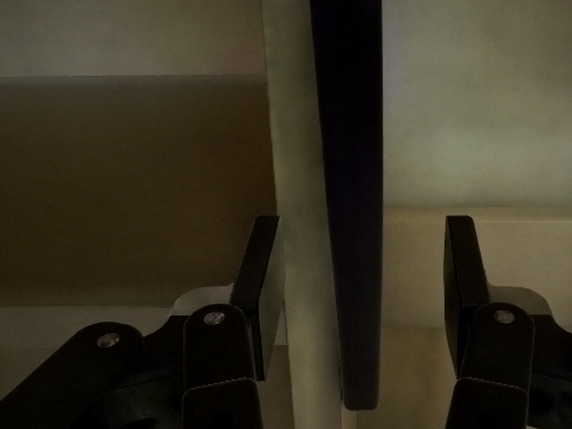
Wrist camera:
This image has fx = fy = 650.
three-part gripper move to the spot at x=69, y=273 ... Left by 10.4 cm / down by 3.8 cm / forward by 4.0 cm
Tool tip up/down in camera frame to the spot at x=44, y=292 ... Down
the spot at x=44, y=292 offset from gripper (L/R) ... Left by 10.7 cm
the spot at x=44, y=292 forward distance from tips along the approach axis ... 3.0 cm
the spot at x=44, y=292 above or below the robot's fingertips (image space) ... Below
